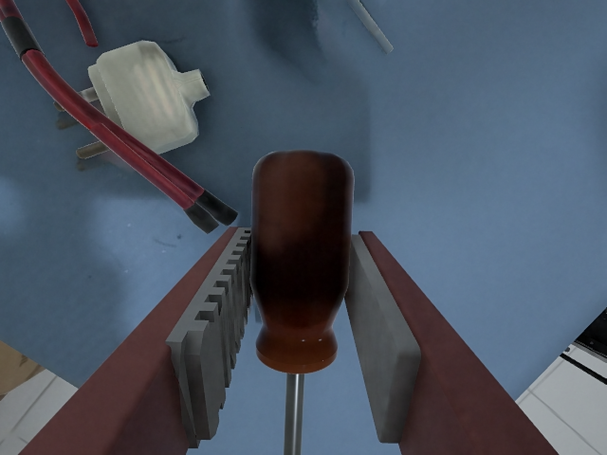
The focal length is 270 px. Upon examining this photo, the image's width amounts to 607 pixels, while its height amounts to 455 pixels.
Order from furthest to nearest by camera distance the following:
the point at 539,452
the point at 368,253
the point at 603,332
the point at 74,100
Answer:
the point at 603,332
the point at 74,100
the point at 368,253
the point at 539,452

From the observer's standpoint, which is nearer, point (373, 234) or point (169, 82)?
point (373, 234)

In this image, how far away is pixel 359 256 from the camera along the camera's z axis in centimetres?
5.9

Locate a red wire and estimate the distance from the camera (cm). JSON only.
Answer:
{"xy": [82, 13], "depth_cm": 10.5}

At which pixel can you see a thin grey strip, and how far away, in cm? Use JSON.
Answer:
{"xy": [362, 10], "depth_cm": 10.8}

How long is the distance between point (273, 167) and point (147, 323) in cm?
3.8

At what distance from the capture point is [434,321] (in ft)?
0.126

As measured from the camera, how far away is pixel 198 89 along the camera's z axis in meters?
0.102

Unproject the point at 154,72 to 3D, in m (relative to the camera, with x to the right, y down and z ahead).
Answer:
(-0.053, -0.056, 0.096)

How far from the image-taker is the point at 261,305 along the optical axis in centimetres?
6.5

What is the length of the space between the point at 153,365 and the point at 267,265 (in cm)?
3.4

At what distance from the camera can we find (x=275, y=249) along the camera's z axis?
2.38 inches

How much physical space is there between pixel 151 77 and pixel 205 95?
0.019 metres

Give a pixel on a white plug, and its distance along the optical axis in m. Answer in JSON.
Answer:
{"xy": [137, 107], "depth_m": 0.097}

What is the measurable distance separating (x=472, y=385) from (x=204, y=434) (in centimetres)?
3.6

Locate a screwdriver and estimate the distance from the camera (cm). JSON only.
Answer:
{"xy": [296, 180], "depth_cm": 5.7}

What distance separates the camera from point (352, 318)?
0.205 feet

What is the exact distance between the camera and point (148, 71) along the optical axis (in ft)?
0.315

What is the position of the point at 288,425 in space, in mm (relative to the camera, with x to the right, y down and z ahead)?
(-4, 54, 73)

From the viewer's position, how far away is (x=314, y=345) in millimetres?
65

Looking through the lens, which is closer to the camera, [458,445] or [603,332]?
[458,445]
